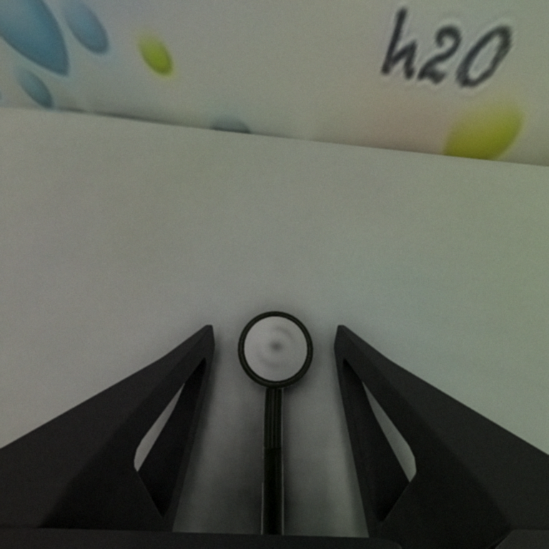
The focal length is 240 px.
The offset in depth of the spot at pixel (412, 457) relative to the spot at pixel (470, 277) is -44 mm.
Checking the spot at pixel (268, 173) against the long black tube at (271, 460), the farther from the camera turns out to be the spot at pixel (268, 173).
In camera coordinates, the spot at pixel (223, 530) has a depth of 90 mm.
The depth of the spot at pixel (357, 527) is 91 mm.
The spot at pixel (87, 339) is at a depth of 124 mm.
